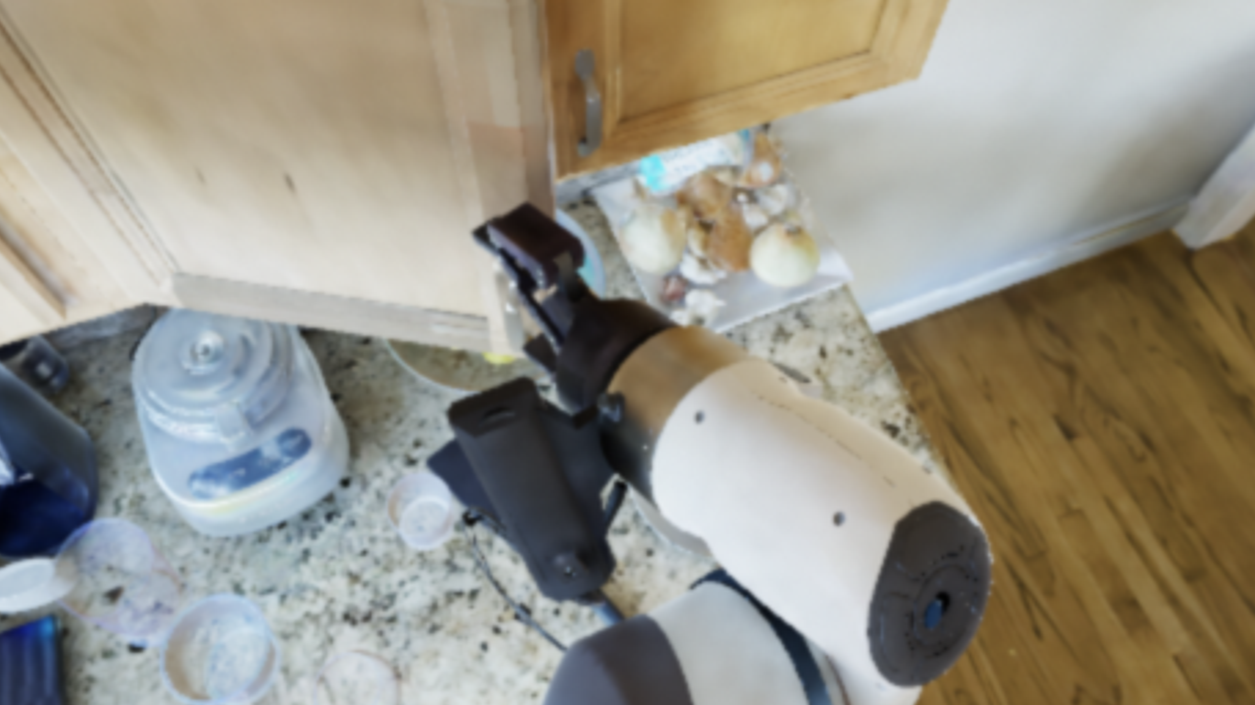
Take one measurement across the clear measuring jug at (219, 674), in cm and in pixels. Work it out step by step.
Actual span ≈ 11.8 cm
Edge pixels: (159, 674), (277, 674)
Apparent span = 277 − 159 = 118 px
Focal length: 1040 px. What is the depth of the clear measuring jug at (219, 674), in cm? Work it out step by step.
Depth = focal length × actual span / apparent span = 1040 × 11.8 / 118 = 104.0 cm
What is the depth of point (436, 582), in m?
1.216
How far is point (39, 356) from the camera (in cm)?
127.3
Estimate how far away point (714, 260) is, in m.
1.397
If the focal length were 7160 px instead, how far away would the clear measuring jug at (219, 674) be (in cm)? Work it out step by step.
Depth = focal length × actual span / apparent span = 7160 × 11.8 / 118 = 716.0 cm
